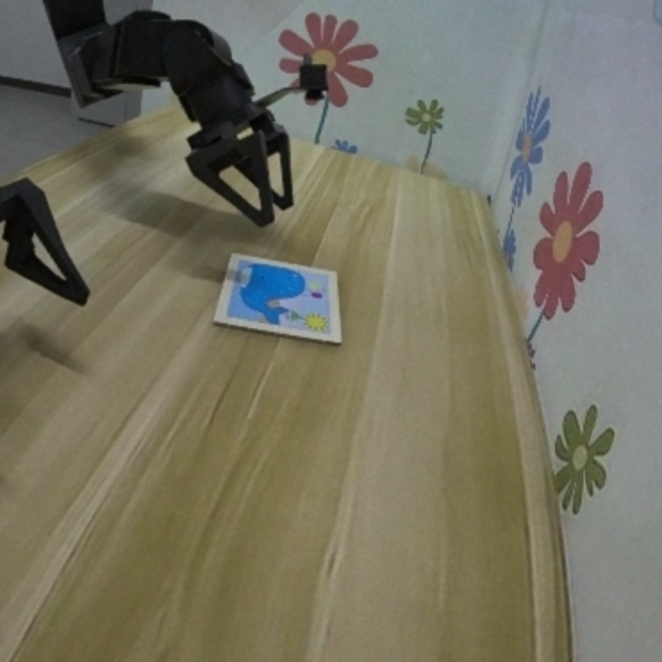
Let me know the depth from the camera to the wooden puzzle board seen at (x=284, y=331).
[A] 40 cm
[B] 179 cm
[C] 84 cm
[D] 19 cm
A
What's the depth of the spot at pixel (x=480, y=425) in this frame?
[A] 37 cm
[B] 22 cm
A
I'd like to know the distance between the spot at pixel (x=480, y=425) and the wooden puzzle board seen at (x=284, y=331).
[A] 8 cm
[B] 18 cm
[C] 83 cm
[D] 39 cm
B
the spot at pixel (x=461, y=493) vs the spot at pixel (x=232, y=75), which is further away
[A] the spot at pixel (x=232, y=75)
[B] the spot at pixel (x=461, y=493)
A
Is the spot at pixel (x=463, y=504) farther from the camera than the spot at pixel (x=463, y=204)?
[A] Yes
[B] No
B
